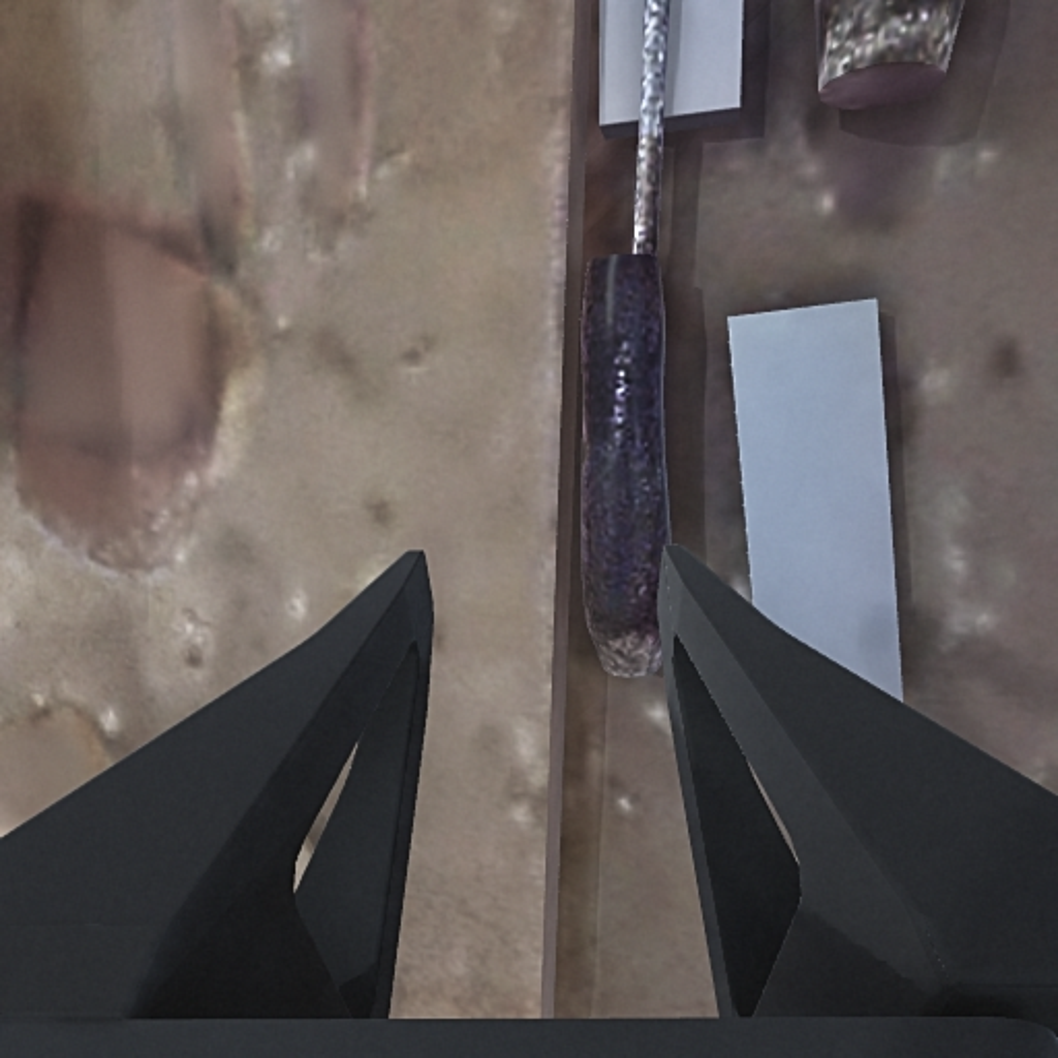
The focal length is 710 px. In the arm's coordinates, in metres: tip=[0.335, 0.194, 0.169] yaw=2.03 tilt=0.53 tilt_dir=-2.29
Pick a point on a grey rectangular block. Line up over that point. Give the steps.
Grey rectangular block: at (718, 56)
Going straight down, the gripper lands at: (603, 514)
Gap right in the picture ~ 0.027 m
Gap up in the picture ~ 0.109 m
Picture right, in the arm's axes = (cos(yaw), sin(yaw)) = (cos(2.03), sin(2.03)) = (-0.443, 0.896)
Picture up, in the arm's axes = (-sin(yaw), cos(yaw)) = (-0.896, -0.443)
Move = gap right * picture right + gap up * picture up = 0.027 * (-0.443, 0.896) + 0.109 * (-0.896, -0.443) = (-0.110, -0.024) m
New position = tip + move = (0.335, 0.194) + (-0.110, -0.024) = (0.225, 0.170) m
Distance to move = sqrt((-0.110)**2 + (-0.024)**2) = 0.113 m
Lined up already (within 0.02 m)? 0.113 >= 0.02, so no
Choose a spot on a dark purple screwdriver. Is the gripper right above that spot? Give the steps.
Dark purple screwdriver: at (637, 540)
Going straight down, the gripper lands at: (603, 514)
Gap right in the picture ~ 0.009 m
Gap up in the picture ~ -0.008 m
Picture right, in the arm's axes = (cos(yaw), sin(yaw)) = (cos(2.03), sin(2.03)) = (-0.443, 0.896)
Picture up, in the arm's axes = (-sin(yaw), cos(yaw)) = (-0.896, -0.443)
Move = gap right * picture right + gap up * picture up = 0.009 * (-0.443, 0.896) + (-0.008) * (-0.896, -0.443) = (0.003, 0.012) m
New position = tip + move = (0.335, 0.194) + (0.003, 0.012) = (0.338, 0.206) m
Distance to move = sqrt(0.003**2 + 0.012**2) = 0.012 m
Lined up (within 0.02 m)? 0.012 < 0.02, so yes
